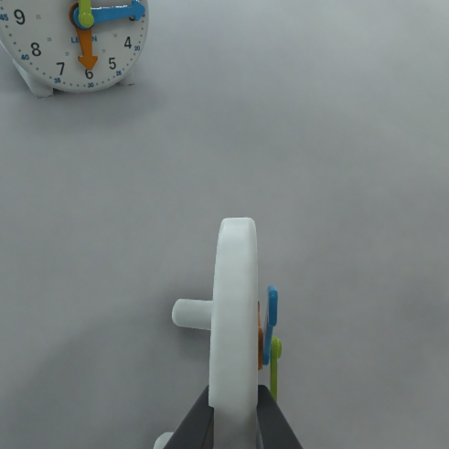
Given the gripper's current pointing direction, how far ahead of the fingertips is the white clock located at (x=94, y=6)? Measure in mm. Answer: Approx. 177 millimeters
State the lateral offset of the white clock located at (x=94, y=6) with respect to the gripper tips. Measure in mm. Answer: 88 millimeters left
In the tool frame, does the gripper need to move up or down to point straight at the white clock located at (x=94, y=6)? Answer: Up
